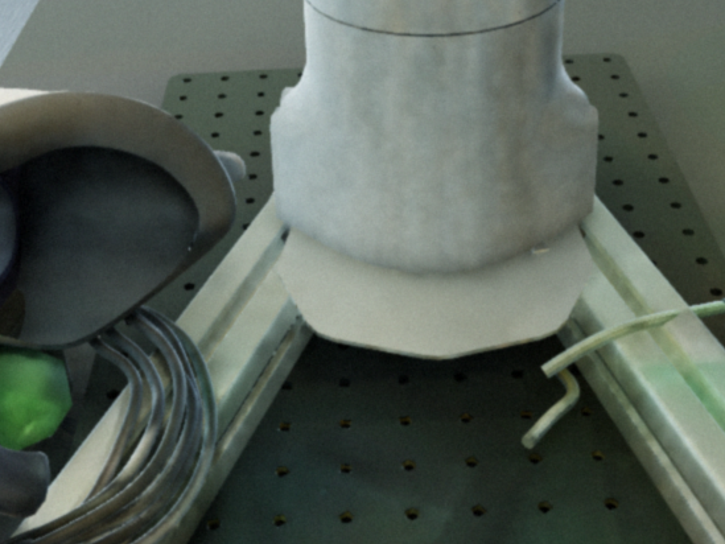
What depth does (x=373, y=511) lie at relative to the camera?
1.319ft

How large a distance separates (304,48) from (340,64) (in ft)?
1.166

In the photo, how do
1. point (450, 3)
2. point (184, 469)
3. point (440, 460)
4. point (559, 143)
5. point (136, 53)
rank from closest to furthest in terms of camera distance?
point (184, 469)
point (450, 3)
point (440, 460)
point (559, 143)
point (136, 53)

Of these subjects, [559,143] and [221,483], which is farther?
[559,143]

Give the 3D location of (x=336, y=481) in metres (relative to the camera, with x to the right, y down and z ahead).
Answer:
(-0.011, 0.083, 0.415)

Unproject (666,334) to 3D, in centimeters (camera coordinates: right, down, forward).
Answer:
(12.3, 2.5, 42.5)

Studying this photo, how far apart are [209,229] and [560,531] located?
0.176 meters

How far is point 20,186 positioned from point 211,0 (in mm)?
454

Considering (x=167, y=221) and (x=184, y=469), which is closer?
(x=184, y=469)

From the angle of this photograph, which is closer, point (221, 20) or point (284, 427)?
point (284, 427)

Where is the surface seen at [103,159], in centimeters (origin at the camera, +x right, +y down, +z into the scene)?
(-10.3, -4.5, 42.1)

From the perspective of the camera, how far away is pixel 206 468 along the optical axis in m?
0.366

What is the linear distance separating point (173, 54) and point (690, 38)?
0.372 m

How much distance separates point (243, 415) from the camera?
0.427m

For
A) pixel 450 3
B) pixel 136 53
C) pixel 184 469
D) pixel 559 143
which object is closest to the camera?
pixel 184 469

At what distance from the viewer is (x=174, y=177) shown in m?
0.405

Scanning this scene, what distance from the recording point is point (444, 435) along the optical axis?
43.3cm

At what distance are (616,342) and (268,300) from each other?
0.146 metres

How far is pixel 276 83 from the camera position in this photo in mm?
698

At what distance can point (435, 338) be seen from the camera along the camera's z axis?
42.3 centimetres

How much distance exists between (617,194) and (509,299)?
16.2 cm

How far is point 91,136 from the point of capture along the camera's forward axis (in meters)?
0.395

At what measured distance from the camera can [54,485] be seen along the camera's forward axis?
0.368 m
